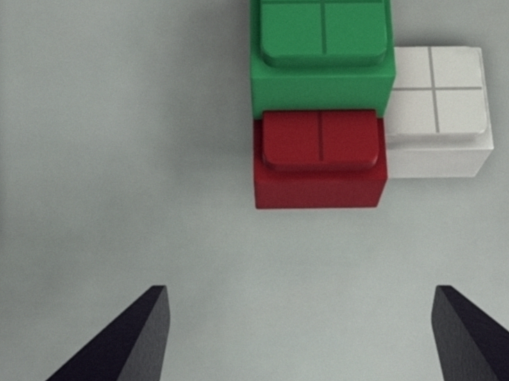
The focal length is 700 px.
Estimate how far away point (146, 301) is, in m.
0.13
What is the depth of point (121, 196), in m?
0.23
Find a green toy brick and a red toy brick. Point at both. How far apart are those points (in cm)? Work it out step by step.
Green toy brick: at (310, 60), depth ≈ 14.8 cm
Red toy brick: at (324, 174), depth ≈ 16.4 cm
Difference in the image plane ≈ 2.3 cm
Depth difference = 16.4 - 14.8 = 1.6 cm
Distance = √(difference in the image plane² + depth difference²) = √(2.3² + 1.6²) = 2.8 cm
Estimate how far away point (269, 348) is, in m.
0.27
